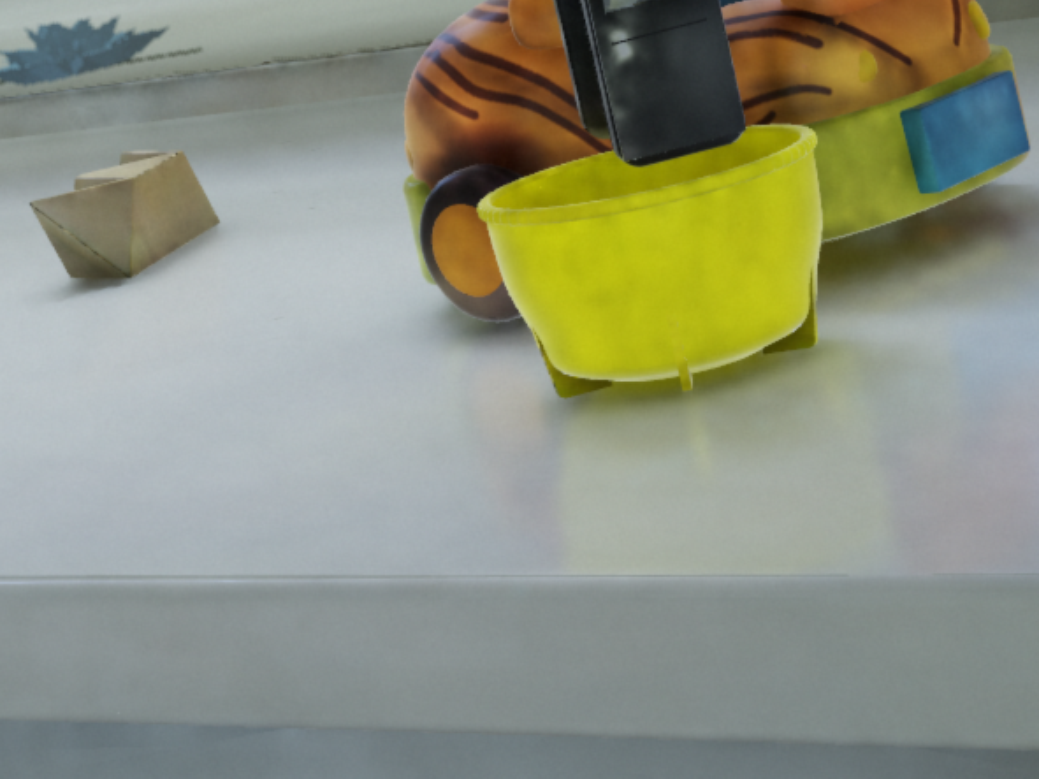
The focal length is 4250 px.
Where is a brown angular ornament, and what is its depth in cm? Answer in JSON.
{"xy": [136, 225], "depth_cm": 98.9}
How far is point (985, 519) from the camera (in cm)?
58.0
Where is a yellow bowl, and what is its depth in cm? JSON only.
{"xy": [649, 238], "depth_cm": 70.0}
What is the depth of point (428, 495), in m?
0.68
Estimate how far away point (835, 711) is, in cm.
57.3
